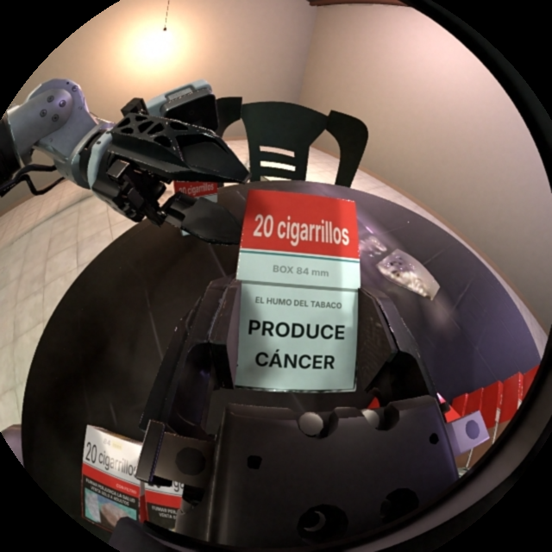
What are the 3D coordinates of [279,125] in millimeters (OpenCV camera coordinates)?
(13, -495, 601)

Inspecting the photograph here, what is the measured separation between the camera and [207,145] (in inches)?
3.16

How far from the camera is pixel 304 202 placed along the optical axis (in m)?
0.101

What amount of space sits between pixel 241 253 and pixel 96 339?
20.4 cm

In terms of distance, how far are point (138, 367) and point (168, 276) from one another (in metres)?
0.114

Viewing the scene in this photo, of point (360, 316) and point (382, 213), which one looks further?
point (382, 213)

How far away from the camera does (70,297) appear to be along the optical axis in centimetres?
19.0

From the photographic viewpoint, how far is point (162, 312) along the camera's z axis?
206 mm

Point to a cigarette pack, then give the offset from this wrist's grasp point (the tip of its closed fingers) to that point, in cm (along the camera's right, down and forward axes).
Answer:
[302,249], offset (0.1, -1.3, -1.1)

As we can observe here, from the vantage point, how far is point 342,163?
25.80 inches

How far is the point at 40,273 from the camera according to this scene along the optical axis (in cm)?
94.6

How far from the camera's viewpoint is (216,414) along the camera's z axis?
15.1 cm

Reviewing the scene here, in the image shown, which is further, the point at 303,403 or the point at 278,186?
the point at 278,186

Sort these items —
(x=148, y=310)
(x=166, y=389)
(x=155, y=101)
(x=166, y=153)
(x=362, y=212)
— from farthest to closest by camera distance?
(x=362, y=212) > (x=148, y=310) > (x=155, y=101) > (x=166, y=153) > (x=166, y=389)

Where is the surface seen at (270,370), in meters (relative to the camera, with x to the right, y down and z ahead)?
(-0.002, 0.038, 0.082)

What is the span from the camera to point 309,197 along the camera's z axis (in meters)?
0.102

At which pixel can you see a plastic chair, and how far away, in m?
[298,122], 0.602 m

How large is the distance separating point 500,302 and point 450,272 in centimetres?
18.3

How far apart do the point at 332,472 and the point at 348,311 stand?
75mm

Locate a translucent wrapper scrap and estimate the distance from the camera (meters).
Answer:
(403,266), 0.301 meters
